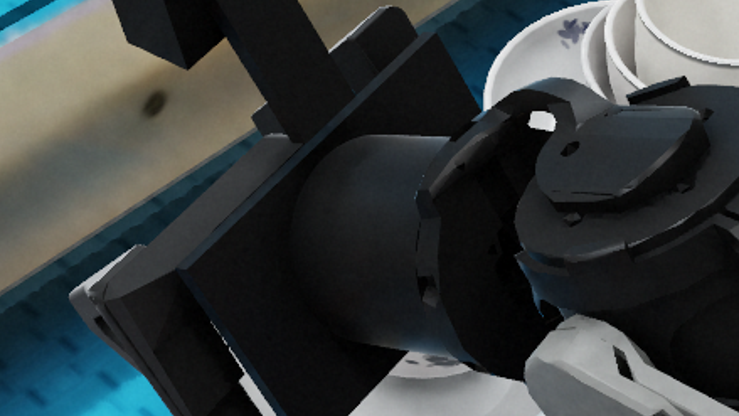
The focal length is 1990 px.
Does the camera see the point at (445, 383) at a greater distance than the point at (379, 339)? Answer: yes
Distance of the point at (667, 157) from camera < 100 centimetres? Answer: yes
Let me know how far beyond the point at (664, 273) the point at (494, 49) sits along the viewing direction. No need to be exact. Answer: Just about 51 centimetres.
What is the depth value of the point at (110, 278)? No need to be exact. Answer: Roughly 53 centimetres.
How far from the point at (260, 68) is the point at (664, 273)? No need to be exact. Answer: I get 13 centimetres.
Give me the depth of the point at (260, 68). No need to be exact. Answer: Maybe 50 centimetres.
